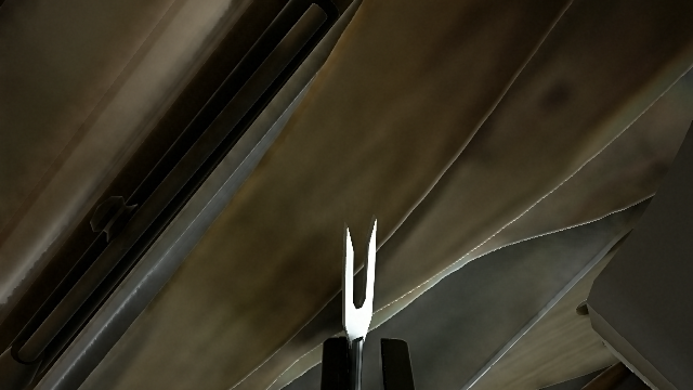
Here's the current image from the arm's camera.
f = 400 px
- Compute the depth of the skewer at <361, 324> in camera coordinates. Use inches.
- approx. 3 in
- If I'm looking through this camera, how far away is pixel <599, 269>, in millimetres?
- approx. 122 mm
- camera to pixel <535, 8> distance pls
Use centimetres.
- approx. 7 cm
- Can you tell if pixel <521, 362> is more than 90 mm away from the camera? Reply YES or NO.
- YES
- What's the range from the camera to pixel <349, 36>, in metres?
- approx. 0.07 m
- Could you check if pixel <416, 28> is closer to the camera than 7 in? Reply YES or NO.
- YES
